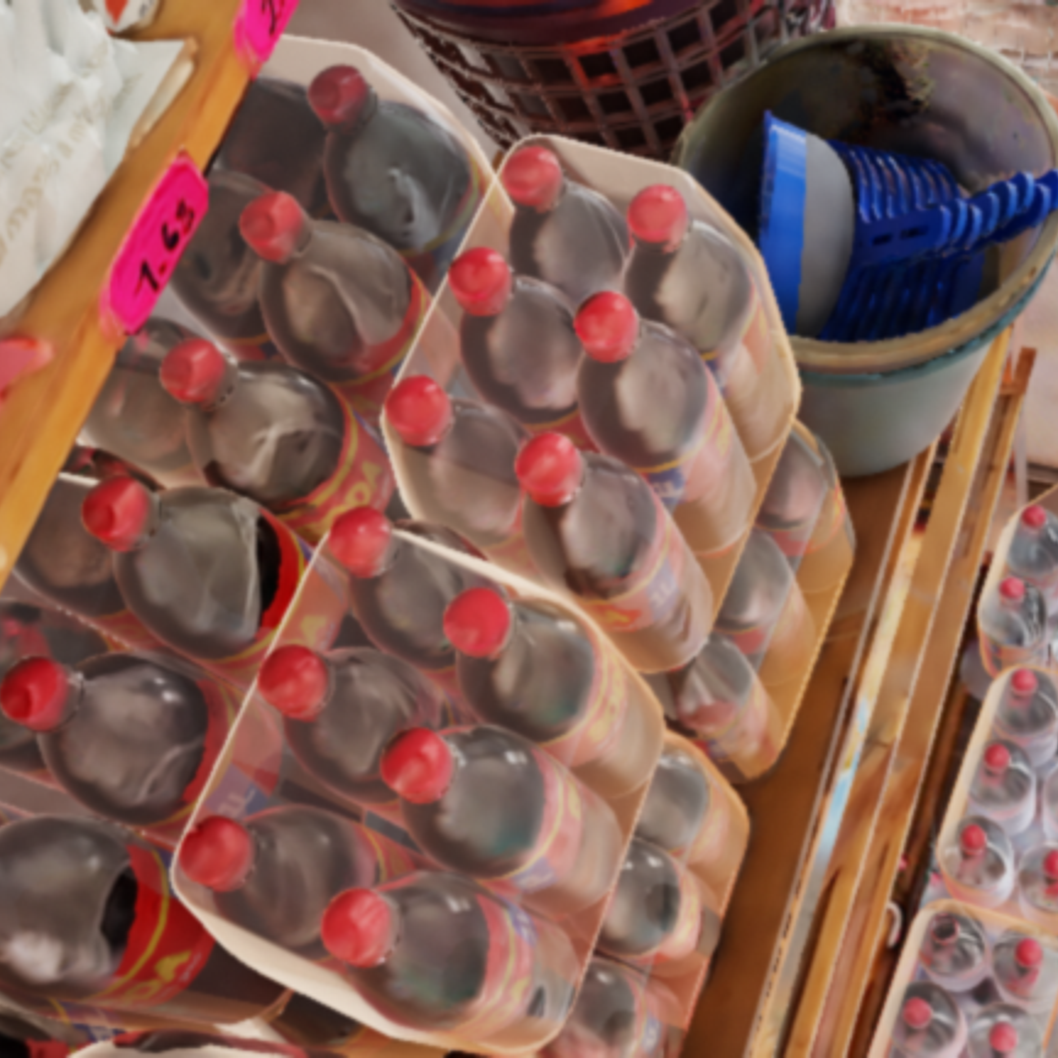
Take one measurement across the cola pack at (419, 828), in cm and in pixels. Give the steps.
Actual span ≈ 19.7 cm
Edge pixels: (338, 1008), (532, 583)
Span in pixels = √((532 - 338)² + (1008 - 583)²) = 467 px
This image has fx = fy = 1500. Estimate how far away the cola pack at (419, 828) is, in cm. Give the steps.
Depth = focal length × actual span / span in pixels = 1500 × 19.7 / 467 = 63.3 cm
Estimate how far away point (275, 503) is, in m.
0.717
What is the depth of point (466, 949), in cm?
64.9
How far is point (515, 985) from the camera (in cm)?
69.6
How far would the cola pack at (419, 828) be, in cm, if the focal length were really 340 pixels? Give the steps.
Depth = focal length × actual span / span in pixels = 340 × 19.7 / 467 = 14.3 cm
